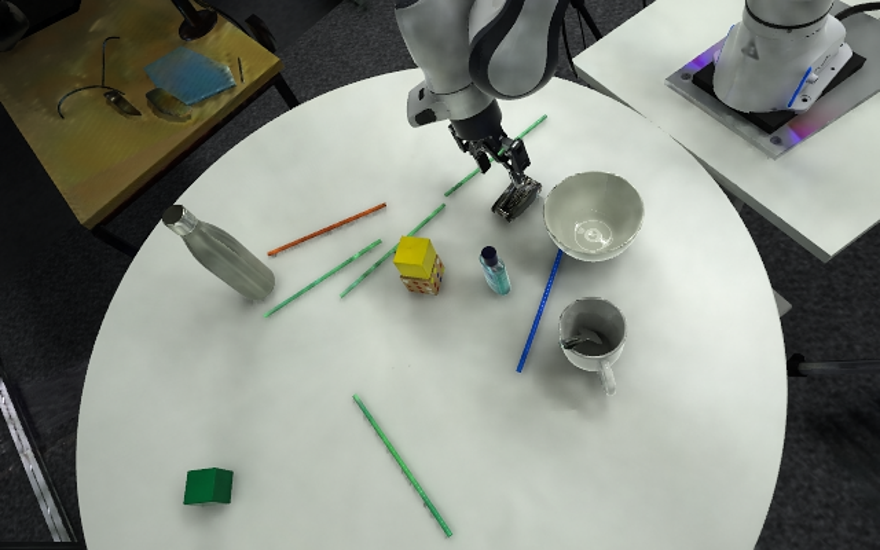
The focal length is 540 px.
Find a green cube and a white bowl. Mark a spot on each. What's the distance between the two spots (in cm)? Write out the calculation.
Green cube: pixel (219, 490), depth: about 82.5 cm
White bowl: pixel (612, 217), depth: about 89.3 cm
Gap in the image plane: about 75.5 cm
Depth gap = 89.3 - 82.5 = 6.8 cm
Total distance = sqrt(gap in the image plane^2 + depth gap^2) = sqrt(75.5^2 + 6.8^2) = 75.8 cm
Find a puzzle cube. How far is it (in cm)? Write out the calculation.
Location: (433, 279)
Edges: (408, 291), (444, 270)
Apparent size = sqrt((444 - 408)^2 + (291 - 270)^2) = 42 px
Real size: about 7.1 cm
Depth = focal length * real size / apparent size = 540 * 7.1 / 42 = 91.3 cm
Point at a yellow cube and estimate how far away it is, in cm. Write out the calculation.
Location: (417, 252)
Edges: (412, 276), (417, 238)
Apparent size = sqrt((417 - 412)^2 + (276 - 238)^2) = 38 px
Real size: about 6.3 cm
Depth = focal length * real size / apparent size = 540 * 6.3 / 38 = 89.5 cm
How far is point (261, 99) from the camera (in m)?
2.382
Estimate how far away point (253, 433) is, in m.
0.890
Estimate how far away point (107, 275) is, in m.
2.135
